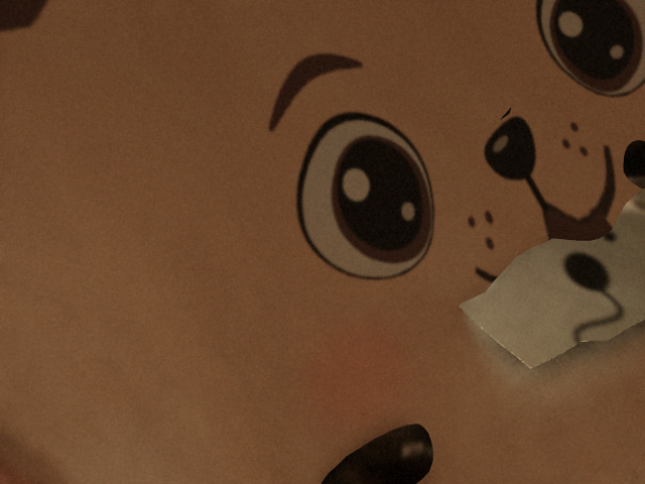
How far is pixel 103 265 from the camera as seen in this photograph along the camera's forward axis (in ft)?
0.480

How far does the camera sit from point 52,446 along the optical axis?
0.111 metres

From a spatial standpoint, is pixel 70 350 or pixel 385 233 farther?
pixel 385 233

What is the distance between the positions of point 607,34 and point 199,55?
0.520 ft

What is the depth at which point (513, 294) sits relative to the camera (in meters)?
0.201

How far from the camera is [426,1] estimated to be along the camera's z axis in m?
0.209

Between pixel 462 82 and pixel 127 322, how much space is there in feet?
0.479

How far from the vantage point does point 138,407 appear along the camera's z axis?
137 mm

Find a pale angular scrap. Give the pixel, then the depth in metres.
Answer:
(582,290), 0.201 metres

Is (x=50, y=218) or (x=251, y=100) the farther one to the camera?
(x=251, y=100)

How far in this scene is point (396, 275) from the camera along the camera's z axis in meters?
0.198

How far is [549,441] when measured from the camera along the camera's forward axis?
178 mm

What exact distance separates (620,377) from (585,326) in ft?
0.065

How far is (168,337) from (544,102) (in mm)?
164

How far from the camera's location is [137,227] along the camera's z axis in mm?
158

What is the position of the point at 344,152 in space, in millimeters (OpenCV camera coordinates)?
(8, -31, 198)

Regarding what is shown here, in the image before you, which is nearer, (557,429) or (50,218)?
(50,218)

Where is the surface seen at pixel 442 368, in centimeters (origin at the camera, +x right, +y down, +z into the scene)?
(4.0, 4.2, 19.1)
